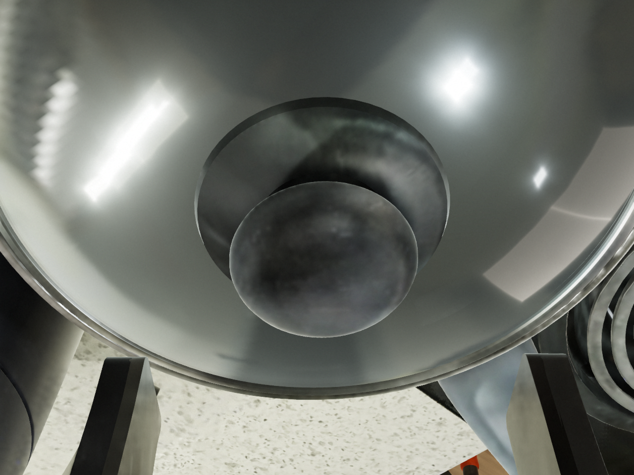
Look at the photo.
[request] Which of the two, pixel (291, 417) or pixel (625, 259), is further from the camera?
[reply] pixel (291, 417)
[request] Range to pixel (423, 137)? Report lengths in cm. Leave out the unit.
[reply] 15.7
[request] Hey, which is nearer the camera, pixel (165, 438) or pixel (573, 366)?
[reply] pixel (573, 366)
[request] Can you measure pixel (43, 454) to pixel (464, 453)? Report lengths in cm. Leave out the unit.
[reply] 31.2
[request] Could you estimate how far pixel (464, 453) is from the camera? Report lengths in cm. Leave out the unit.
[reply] 52.2
